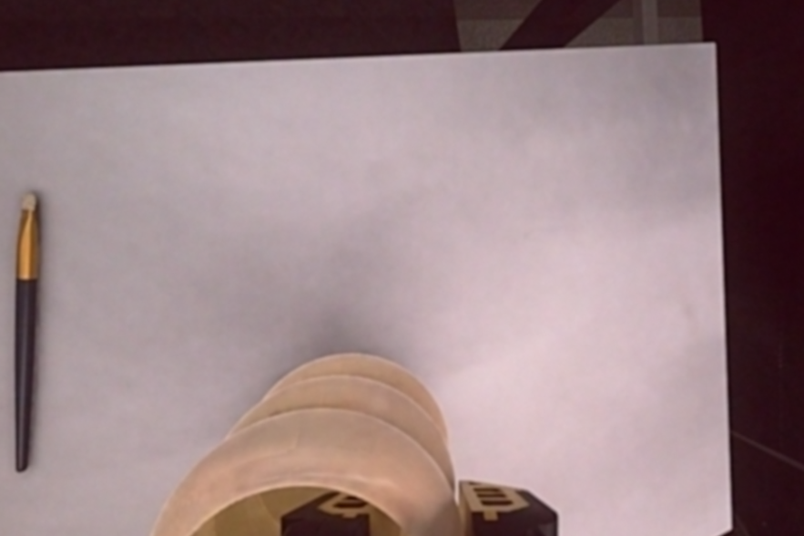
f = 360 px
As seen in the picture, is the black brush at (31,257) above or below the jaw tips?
above
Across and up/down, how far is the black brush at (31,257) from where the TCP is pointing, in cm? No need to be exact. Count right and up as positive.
[-21, +11]
